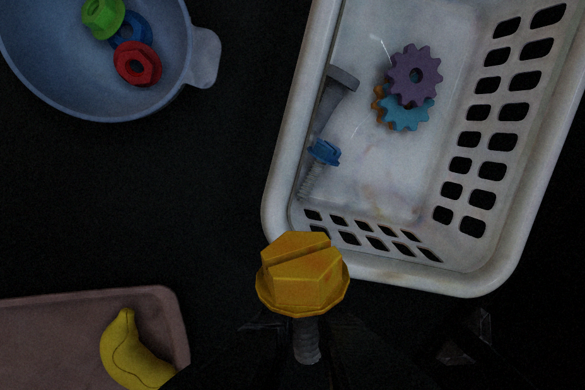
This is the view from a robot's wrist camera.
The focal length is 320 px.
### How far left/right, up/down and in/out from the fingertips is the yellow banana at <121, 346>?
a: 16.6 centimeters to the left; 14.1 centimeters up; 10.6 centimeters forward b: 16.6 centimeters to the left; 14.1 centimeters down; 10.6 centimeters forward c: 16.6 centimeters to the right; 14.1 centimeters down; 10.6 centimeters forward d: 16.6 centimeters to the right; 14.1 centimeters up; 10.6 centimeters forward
b

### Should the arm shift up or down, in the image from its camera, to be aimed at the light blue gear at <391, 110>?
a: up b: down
a

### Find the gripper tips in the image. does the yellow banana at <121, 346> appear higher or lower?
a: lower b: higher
a

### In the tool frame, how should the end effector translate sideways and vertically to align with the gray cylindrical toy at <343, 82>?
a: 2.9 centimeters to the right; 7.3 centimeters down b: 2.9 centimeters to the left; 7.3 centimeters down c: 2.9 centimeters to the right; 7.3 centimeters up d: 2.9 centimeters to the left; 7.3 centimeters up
c

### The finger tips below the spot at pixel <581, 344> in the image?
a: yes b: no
b

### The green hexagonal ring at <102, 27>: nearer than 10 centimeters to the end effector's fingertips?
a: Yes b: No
b

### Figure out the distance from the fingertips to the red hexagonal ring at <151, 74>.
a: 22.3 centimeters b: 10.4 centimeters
a

